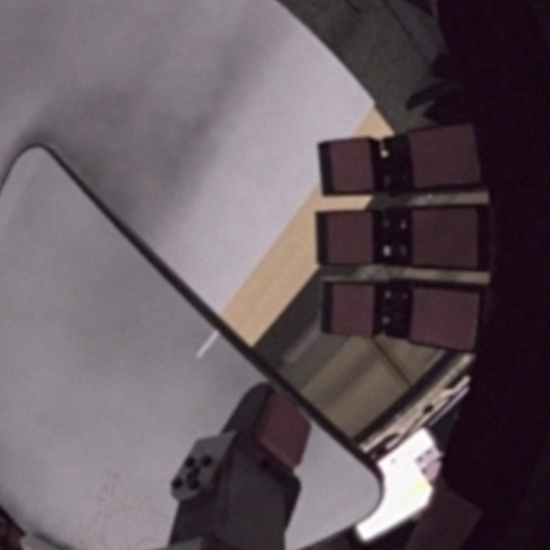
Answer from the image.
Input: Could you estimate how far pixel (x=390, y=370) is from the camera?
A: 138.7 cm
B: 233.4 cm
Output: A
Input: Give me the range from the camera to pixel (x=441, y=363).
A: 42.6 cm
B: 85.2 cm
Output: B
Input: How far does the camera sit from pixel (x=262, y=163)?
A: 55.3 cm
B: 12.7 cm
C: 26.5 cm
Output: C
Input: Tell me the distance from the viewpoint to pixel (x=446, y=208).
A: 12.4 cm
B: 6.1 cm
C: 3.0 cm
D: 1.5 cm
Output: A
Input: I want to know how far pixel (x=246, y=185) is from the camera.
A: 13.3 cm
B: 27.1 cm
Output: B
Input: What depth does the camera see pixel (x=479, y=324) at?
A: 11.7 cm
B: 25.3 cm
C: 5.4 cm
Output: A
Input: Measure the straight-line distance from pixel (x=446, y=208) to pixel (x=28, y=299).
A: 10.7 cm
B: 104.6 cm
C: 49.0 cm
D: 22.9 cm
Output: D
